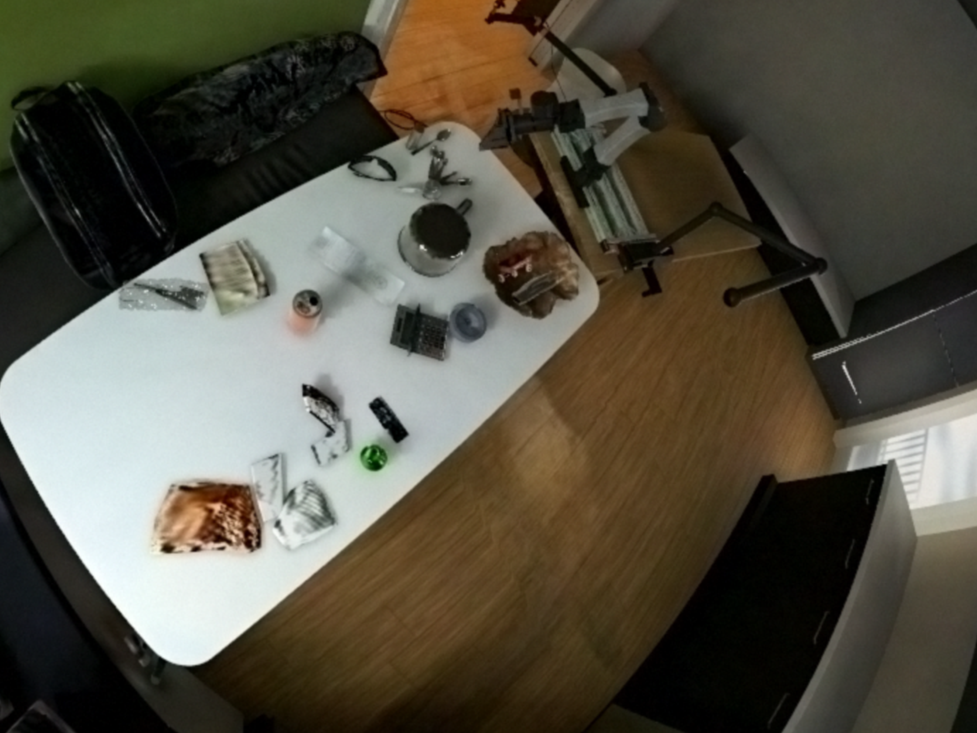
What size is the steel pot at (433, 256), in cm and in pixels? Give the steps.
True size ≈ 18.7 cm
Edges: (434, 202), (434, 276)
Apparent size = 276 − 202 = 74 px
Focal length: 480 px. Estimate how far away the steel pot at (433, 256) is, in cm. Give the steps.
Depth = focal length × true size ÷ apparent size = 480 × 18.7 ÷ 74 = 121.3 cm
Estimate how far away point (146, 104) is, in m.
1.11
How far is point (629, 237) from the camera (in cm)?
150.3
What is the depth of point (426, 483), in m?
1.77
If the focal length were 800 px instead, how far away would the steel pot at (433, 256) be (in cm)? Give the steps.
Depth = focal length × true size ÷ apparent size = 800 × 18.7 ÷ 74 = 202.2 cm
